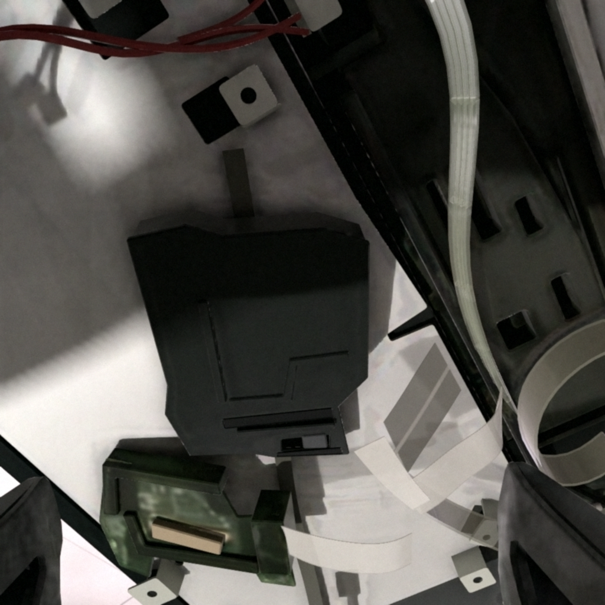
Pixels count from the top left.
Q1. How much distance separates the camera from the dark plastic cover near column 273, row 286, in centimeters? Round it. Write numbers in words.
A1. fourteen centimetres

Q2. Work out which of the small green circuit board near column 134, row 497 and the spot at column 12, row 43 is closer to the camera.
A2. the spot at column 12, row 43

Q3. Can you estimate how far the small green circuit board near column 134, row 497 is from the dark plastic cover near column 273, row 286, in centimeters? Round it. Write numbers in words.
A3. nine centimetres

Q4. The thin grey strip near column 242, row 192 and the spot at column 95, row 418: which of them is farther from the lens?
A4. the spot at column 95, row 418

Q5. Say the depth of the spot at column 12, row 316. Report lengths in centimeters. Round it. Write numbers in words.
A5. sixteen centimetres

